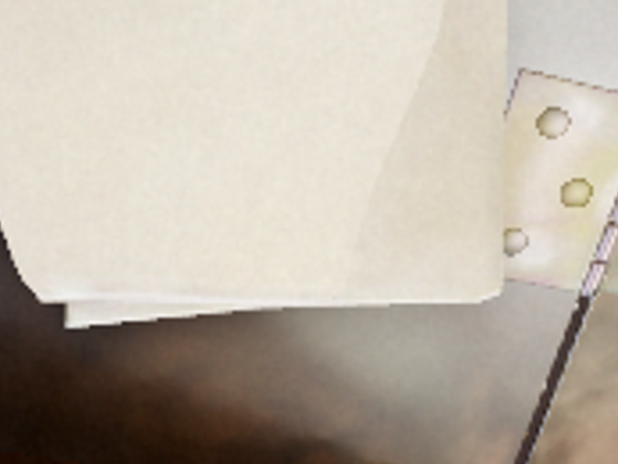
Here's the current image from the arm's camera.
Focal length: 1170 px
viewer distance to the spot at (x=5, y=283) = 23.1cm.
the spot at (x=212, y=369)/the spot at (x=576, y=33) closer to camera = The spot at (x=576, y=33).
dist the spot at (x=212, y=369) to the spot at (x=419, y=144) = 6.6cm.
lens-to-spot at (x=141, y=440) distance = 25.0cm.
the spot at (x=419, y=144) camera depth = 21.1cm.
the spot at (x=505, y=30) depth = 20.2cm.
